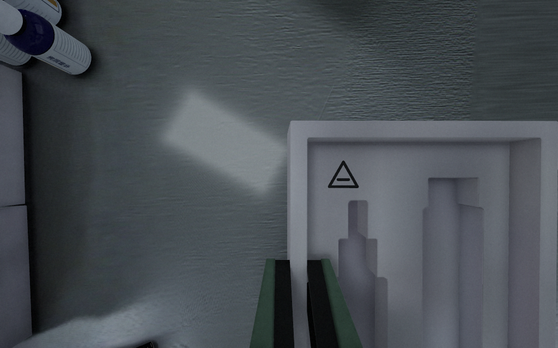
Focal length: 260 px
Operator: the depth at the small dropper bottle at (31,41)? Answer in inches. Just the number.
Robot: 8.0
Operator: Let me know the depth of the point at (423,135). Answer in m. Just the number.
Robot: 0.128
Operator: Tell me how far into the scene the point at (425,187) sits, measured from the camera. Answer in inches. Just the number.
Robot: 5.7
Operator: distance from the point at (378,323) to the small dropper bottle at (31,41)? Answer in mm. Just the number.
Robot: 327
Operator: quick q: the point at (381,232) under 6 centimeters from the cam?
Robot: no
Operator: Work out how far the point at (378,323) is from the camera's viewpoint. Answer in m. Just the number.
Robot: 0.159
